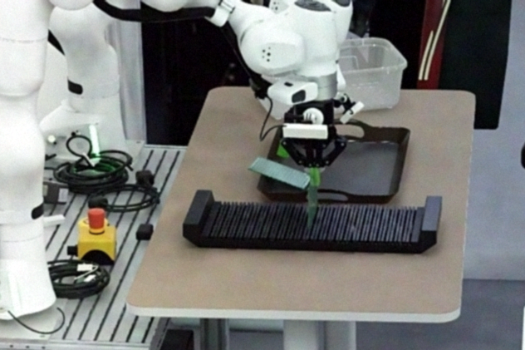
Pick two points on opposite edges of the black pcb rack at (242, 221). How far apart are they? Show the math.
True size: about 48.2 cm
Edges: (185, 218), (439, 225)
Size in the image = sqrt((439 - 185)^2 + (225 - 218)^2) = 254 px
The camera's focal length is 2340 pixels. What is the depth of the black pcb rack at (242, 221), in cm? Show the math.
Distance from the camera = focal length * true size / size in the image = 2340 * 48.2 / 254 = 444.0 cm
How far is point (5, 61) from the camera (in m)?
4.23
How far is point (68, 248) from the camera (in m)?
4.70
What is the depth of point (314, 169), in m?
4.46
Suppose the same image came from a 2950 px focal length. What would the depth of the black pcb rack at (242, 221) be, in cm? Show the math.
Distance from the camera = focal length * true size / size in the image = 2950 * 48.2 / 254 = 559.8 cm
